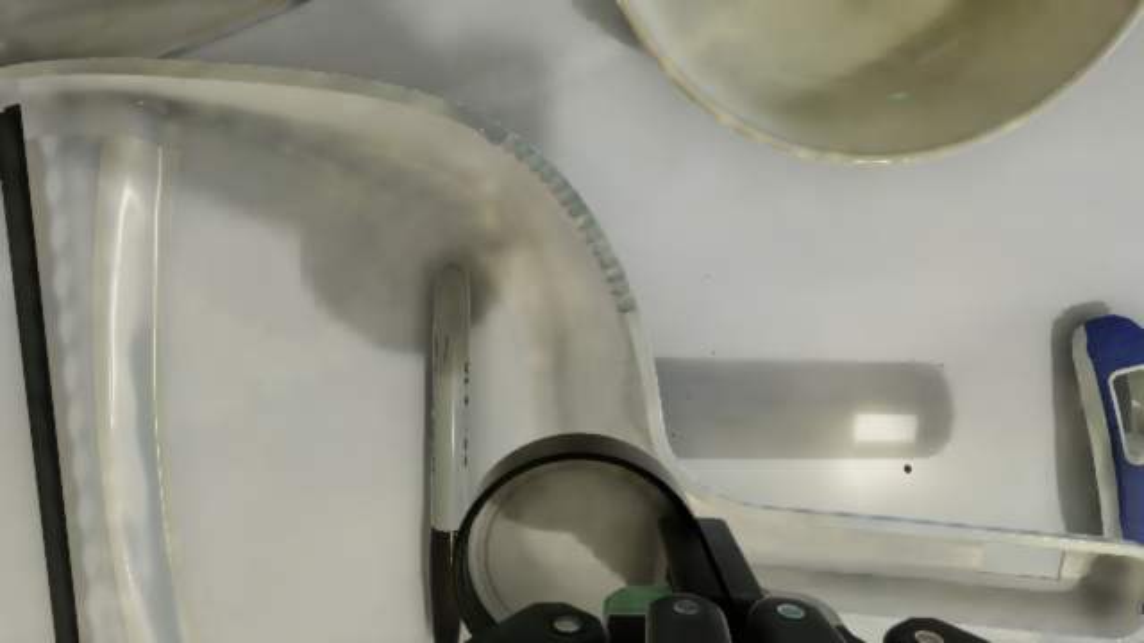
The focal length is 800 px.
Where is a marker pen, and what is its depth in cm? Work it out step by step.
Pixel: (454, 495)
Edges: (448, 531), (452, 262)
Size in pixels = √((452 − 448)² + (531 − 262)²) = 269 px
Real size ≈ 8.8 cm
Distance = focal length × real size ÷ size in pixels = 800 × 8.8 ÷ 269 = 26.2 cm
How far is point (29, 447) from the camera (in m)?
0.267
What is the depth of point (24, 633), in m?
0.282
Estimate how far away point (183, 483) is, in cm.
26.6
